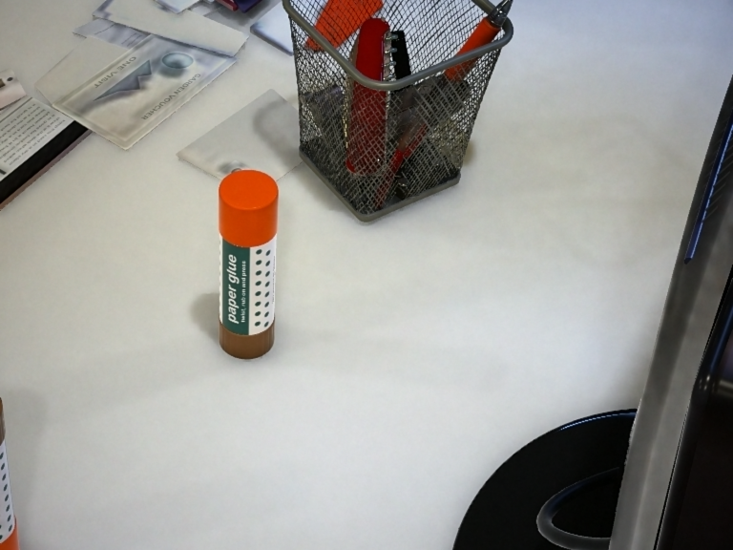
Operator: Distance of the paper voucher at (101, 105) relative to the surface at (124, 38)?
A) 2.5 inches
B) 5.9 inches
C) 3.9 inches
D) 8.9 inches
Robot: A
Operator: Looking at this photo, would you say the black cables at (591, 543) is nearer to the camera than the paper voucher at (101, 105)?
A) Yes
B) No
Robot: A
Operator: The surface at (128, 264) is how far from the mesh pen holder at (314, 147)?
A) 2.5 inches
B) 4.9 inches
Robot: B
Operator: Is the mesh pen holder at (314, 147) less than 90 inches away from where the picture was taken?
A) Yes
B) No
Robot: A
